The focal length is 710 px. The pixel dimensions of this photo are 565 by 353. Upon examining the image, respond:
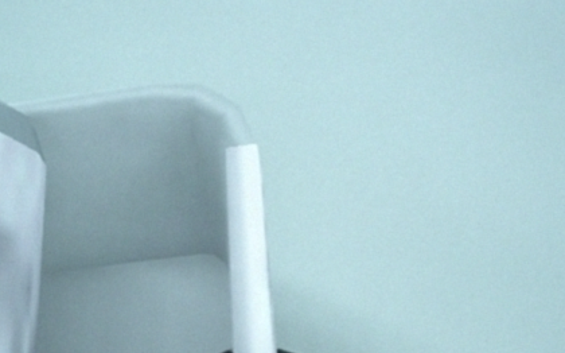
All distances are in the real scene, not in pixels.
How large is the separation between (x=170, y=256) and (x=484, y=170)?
0.520ft

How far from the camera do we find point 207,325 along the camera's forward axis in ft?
0.92

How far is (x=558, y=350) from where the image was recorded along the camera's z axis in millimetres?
297

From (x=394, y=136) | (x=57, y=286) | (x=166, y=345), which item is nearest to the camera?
(x=166, y=345)

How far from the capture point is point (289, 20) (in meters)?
0.43

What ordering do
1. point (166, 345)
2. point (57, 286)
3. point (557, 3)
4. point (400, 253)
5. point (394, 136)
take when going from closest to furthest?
1. point (166, 345)
2. point (57, 286)
3. point (400, 253)
4. point (394, 136)
5. point (557, 3)

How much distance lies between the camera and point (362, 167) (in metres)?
0.36

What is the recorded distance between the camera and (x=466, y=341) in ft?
1.00

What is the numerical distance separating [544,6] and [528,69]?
0.165 ft

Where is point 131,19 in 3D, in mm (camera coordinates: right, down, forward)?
(-99, -102, 450)

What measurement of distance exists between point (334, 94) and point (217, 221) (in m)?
0.14

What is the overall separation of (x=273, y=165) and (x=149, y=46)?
4.97 inches

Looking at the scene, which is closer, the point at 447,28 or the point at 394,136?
the point at 394,136

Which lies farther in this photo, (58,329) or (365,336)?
(365,336)

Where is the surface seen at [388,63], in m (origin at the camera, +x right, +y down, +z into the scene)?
(0.059, -0.063, 0.398)

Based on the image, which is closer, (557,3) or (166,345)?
(166,345)

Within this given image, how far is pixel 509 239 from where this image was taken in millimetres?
328

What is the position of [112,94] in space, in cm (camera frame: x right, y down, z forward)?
(-6.1, -2.9, 24.7)

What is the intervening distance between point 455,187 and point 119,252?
6.39 inches

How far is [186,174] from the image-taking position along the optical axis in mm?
266

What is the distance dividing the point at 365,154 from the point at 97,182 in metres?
0.15

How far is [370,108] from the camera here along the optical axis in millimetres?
382

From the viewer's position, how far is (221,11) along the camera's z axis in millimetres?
443
